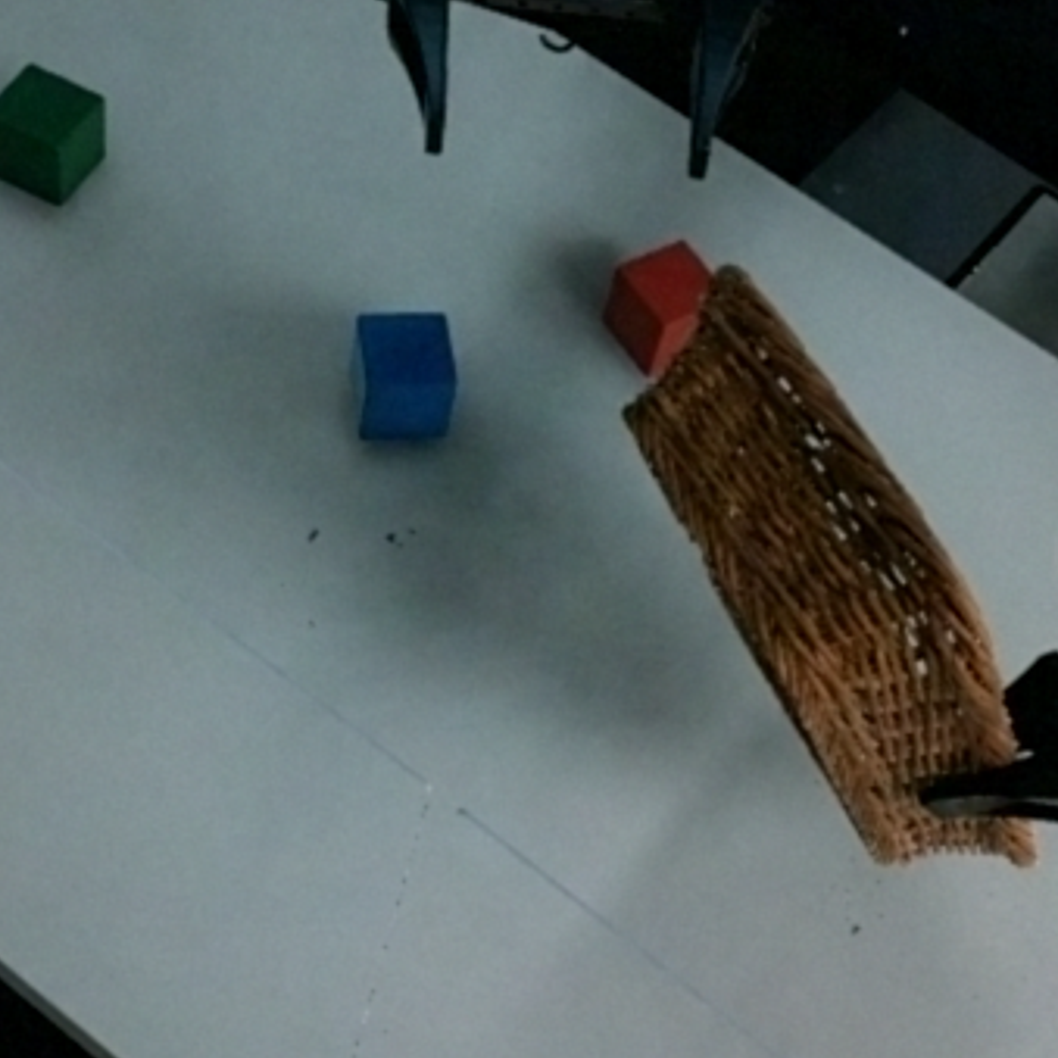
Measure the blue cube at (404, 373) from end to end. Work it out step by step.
Actual span ~ 6.9 cm
Opposite edges: (404, 312), (404, 439)
Span in the image = 439 - 312 = 127 px
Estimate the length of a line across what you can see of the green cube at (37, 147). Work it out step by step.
Actual span ~ 6.7 cm
Opposite edges: (18, 188), (69, 81)
Span in the image = sqrt((69 - 18)**2 + (188 - 81)**2) = 119 px
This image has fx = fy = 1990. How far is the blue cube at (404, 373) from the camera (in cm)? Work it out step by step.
Distance from the camera = focal length * actual span / span in the image = 1990 * 6.9 / 127 = 108.1 cm
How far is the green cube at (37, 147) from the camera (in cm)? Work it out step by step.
Distance from the camera = focal length * actual span / span in the image = 1990 * 6.7 / 119 = 112.0 cm
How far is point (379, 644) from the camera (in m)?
1.01
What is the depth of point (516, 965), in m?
0.93
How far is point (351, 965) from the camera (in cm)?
91.5
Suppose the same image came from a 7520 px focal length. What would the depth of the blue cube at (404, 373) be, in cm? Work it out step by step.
Distance from the camera = focal length * actual span / span in the image = 7520 * 6.9 / 127 = 408.6 cm
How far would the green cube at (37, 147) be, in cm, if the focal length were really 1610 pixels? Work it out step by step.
Distance from the camera = focal length * actual span / span in the image = 1610 * 6.7 / 119 = 90.6 cm
